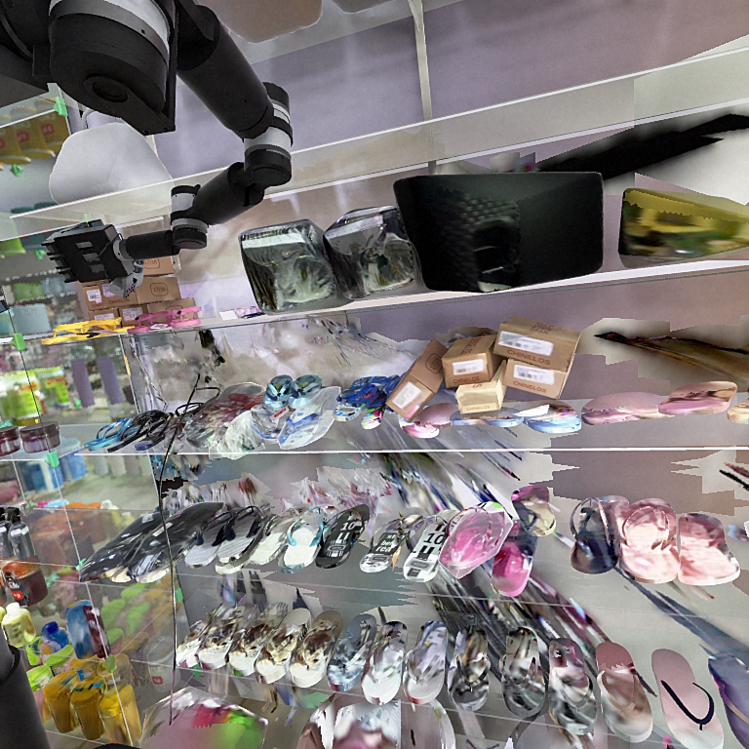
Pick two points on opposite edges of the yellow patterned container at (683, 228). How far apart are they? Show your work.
Physical size: about 11.7 cm
Opposite edges: (683, 192), (683, 262)
Size in pixels = 262 - 192 = 70 px
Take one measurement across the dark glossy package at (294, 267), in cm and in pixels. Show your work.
Physical size: about 17.8 cm
Opposite edges: (247, 277), (329, 261)
Size in pixels = sqrt((329 - 247)^2 + (277 - 261)^2) = 84 px
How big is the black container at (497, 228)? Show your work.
Physical size: about 38.3 cm
Opposite edges: (407, 235), (603, 230)
Size in pixels = sqrt((603 - 407)^2 + (235 - 230)^2) = 196 px
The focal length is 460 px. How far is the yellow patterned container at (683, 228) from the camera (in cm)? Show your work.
Depth = focal length * physical size / size in pixels = 460 * 11.7 / 70 = 76.9 cm
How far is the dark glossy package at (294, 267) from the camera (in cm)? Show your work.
Depth = focal length * physical size / size in pixels = 460 * 17.8 / 84 = 97.5 cm
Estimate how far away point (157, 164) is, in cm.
115.8
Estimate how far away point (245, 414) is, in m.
1.086
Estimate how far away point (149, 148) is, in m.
1.145
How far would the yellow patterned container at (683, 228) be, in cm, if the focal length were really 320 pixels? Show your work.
Depth = focal length * physical size / size in pixels = 320 * 11.7 / 70 = 53.5 cm
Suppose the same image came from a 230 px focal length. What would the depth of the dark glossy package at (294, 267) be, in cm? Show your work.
Depth = focal length * physical size / size in pixels = 230 * 17.8 / 84 = 48.7 cm
